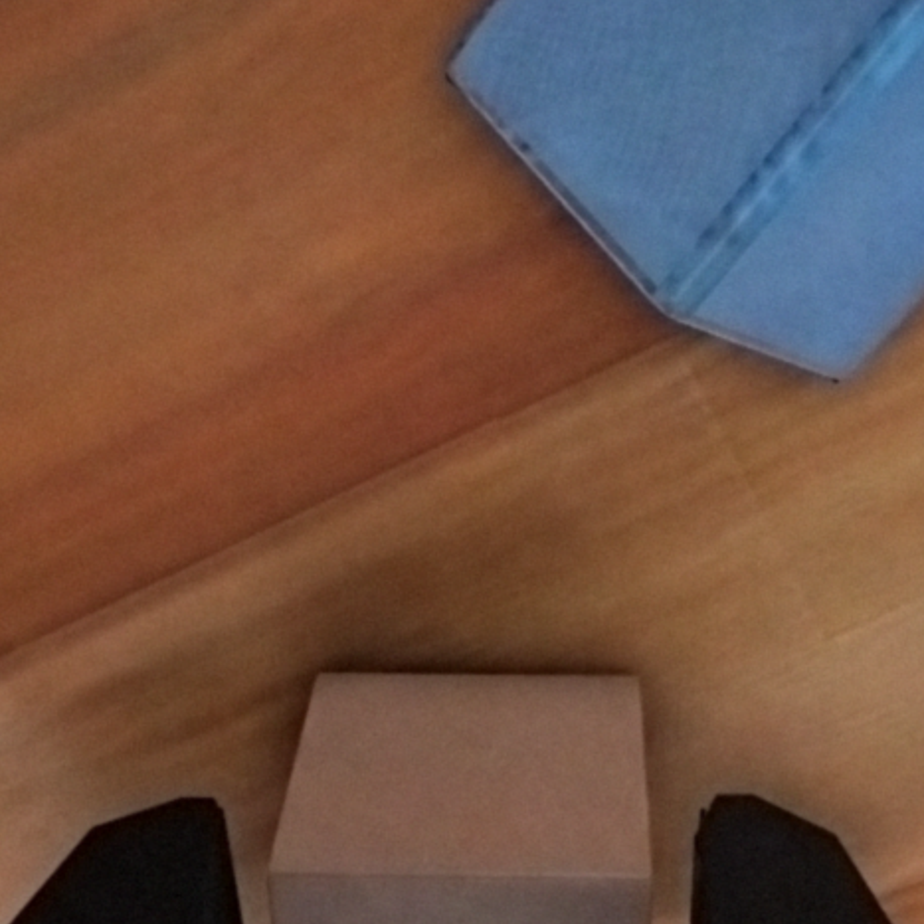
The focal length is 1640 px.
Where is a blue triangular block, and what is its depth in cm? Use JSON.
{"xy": [744, 34], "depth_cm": 10.7}
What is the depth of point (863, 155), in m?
0.11
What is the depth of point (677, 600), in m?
0.14
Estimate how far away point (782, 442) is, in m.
0.14
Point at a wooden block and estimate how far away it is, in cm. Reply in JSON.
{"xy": [471, 899], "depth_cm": 12.4}
